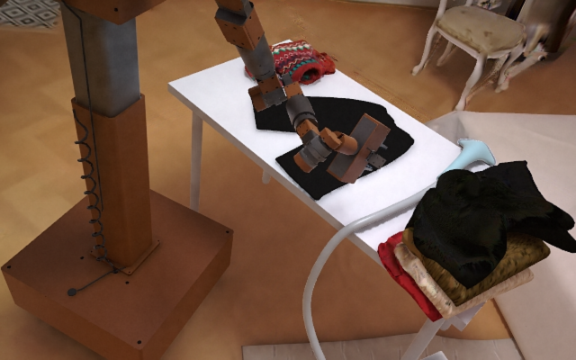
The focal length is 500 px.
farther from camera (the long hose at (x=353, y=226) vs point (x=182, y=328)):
point (x=182, y=328)
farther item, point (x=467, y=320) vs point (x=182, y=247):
point (x=182, y=247)
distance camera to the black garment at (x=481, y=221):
3.9 feet
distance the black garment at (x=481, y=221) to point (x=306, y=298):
1.7 feet
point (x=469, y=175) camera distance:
4.2 feet
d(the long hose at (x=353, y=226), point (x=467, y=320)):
1.2 feet
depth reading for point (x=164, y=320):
5.2 feet
